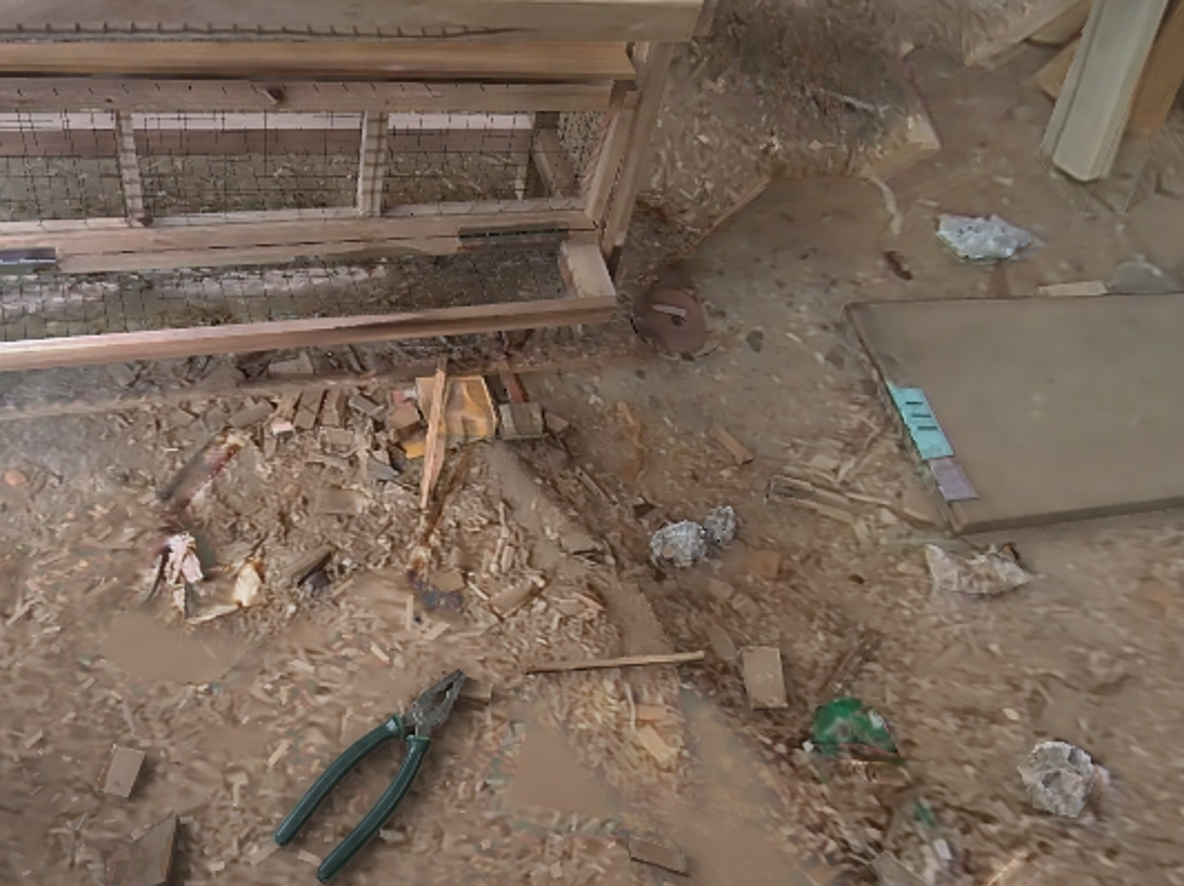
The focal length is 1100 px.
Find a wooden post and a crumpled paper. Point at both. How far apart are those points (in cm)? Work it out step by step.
Wooden post: pixel (1145, 72), depth ≈ 132.2 cm
Crumpled paper: pixel (1051, 771), depth ≈ 89.4 cm
Difference in the image plane ≈ 76.7 cm
Depth difference = 132.2 − 89.4 = 42.8 cm
Straight-line distance = √(difference in the image plane² + depth difference²) = √(76.7² + 42.8²) = 87.8 cm
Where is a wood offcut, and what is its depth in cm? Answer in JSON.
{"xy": [114, 784], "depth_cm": 75.7}
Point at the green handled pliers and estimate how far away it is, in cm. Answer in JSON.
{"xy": [392, 729], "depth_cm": 80.9}
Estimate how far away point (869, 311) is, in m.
1.187
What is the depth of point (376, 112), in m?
0.846
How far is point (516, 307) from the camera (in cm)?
97.6
